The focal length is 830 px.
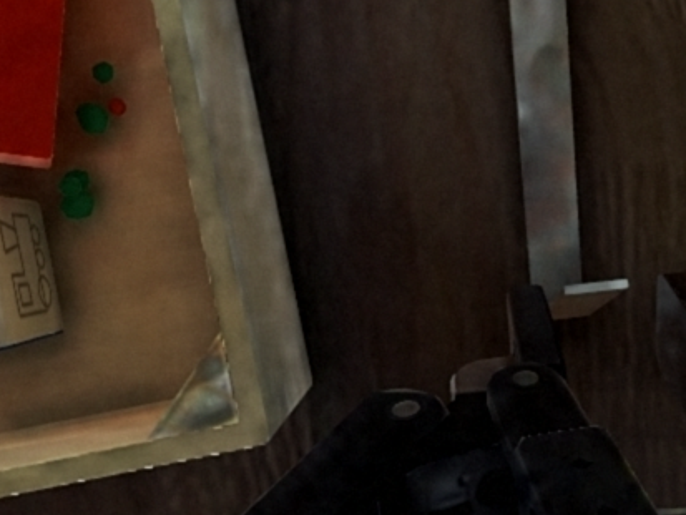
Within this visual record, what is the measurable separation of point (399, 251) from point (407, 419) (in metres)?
0.09

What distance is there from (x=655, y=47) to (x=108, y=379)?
15.0cm

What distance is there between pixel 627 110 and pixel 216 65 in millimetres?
98

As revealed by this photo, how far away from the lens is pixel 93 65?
0.644 feet

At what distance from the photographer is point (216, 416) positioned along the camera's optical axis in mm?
139

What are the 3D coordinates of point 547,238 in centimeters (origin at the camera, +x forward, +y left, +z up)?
(19.2, -4.9, 0.4)

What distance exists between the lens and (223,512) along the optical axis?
20.2cm

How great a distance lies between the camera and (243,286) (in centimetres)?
14.1

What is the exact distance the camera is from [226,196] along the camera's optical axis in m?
0.14

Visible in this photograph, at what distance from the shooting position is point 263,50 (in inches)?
7.94

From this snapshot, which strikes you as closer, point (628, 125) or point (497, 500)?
point (497, 500)

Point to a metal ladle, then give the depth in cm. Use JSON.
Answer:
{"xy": [540, 173], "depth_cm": 18.9}

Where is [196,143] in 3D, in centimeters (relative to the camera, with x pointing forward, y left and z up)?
(13.9, 2.3, 1.8)

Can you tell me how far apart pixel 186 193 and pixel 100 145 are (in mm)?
22

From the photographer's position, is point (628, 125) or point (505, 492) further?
point (628, 125)

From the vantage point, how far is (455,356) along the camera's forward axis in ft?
0.65

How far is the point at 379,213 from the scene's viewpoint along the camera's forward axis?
199 millimetres
